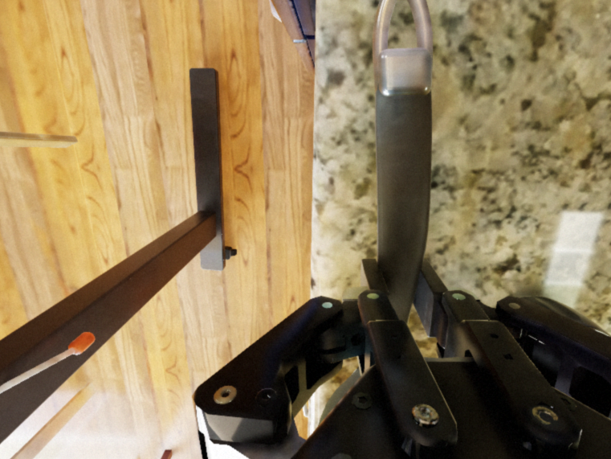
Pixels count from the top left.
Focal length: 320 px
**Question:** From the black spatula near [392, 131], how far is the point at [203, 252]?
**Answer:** approx. 42.7 inches

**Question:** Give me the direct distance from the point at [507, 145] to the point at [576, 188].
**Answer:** approx. 1.8 inches

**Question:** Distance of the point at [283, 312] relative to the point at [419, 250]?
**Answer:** approx. 45.9 inches

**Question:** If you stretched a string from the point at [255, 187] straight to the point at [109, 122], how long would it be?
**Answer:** approx. 19.7 inches

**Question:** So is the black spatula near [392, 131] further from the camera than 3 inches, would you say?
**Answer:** yes

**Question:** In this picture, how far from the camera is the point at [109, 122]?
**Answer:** approx. 42.9 inches

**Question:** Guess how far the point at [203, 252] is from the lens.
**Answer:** approx. 44.8 inches

